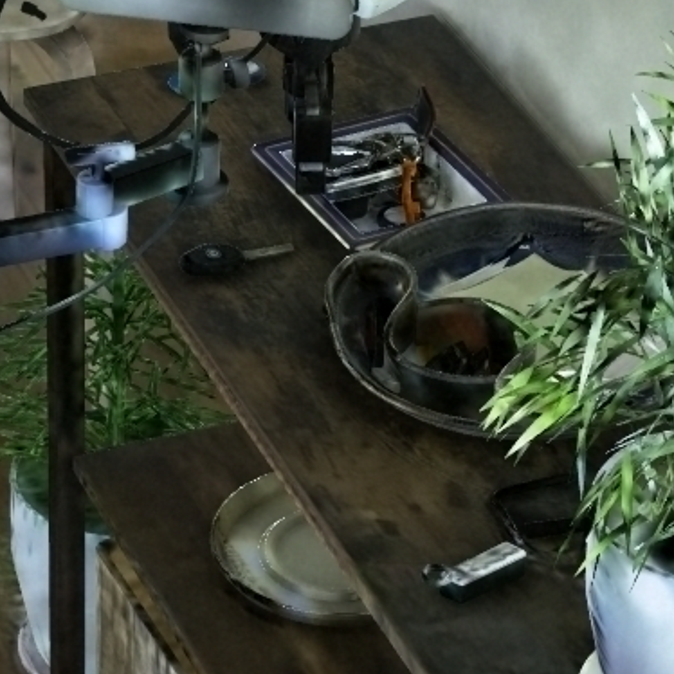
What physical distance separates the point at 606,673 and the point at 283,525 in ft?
2.59

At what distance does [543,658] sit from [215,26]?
1.558 feet

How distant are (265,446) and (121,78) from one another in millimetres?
510

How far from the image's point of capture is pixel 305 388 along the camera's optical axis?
8.942 feet

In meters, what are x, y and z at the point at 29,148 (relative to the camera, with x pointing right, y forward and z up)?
(-0.351, 4.456, 0.215)

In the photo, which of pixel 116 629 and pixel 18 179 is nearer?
pixel 116 629

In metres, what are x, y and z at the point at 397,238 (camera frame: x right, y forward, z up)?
(0.044, 2.818, 0.071)

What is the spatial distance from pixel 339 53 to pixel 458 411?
0.54m

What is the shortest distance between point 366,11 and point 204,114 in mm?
356

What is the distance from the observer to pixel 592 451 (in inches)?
105.17

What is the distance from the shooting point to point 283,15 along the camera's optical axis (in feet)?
7.51

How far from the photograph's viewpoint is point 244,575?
10.135 feet

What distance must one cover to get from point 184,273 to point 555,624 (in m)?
0.48

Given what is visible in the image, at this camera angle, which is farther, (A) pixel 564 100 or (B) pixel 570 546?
(A) pixel 564 100

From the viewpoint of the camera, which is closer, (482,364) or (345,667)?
(482,364)

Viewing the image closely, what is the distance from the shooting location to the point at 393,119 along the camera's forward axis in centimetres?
298.9

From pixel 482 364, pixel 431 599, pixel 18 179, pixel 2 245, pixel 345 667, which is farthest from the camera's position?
pixel 18 179

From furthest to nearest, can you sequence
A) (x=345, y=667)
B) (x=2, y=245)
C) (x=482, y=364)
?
1. (x=345, y=667)
2. (x=482, y=364)
3. (x=2, y=245)

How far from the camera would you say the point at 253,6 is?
2289 mm

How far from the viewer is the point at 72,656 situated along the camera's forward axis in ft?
10.97

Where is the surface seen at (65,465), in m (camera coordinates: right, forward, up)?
(-0.225, 3.230, -0.107)

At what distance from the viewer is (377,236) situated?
2.85m

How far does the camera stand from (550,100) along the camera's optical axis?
3037 millimetres
